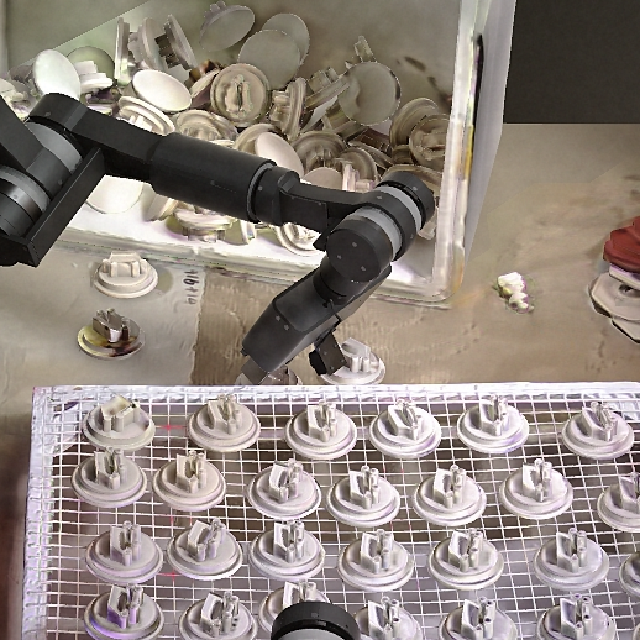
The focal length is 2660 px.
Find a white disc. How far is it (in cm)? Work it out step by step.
Pixel: (129, 276)
Endpoints: (92, 274), (158, 274)
Size in the image = 158 - 92 = 66 px
True size ≈ 6.7 cm
Distance from the camera = focal length * true size / size in the image = 2660 * 6.7 / 66 = 270.0 cm
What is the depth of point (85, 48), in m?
2.944
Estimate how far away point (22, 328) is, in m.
2.660
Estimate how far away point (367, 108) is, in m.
2.800
